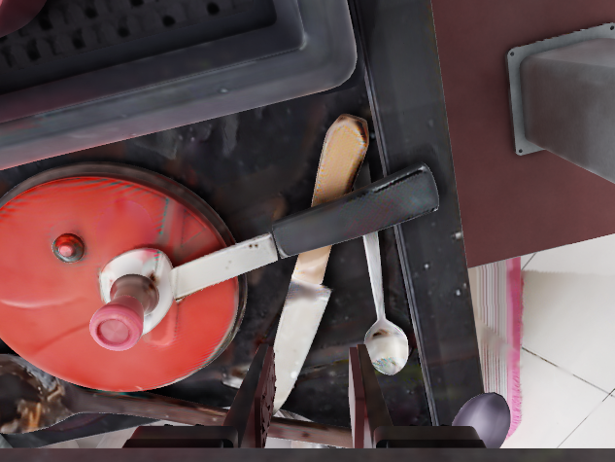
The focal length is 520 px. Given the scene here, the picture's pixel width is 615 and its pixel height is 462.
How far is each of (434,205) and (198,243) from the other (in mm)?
150

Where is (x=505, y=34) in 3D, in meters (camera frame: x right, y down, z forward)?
(0.319, -0.313, 0.844)

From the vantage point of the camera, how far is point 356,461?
109mm

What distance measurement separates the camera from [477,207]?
37.27 inches

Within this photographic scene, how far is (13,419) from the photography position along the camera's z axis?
1.274ft

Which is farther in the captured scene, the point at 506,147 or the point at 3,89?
the point at 506,147

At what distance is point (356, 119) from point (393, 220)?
0.065m

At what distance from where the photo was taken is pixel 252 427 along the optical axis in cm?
15.5

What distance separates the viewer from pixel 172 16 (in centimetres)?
29.8

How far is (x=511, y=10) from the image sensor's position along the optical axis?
2.727 ft

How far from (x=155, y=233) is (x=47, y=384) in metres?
0.162

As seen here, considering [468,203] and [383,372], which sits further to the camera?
[468,203]

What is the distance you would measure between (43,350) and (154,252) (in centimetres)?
11.5

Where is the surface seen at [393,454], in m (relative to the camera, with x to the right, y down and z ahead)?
(0.019, 0.049, 0.111)

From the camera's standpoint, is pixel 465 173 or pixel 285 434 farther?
pixel 465 173

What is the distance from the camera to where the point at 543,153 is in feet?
2.996

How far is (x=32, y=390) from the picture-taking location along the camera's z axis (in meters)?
0.392
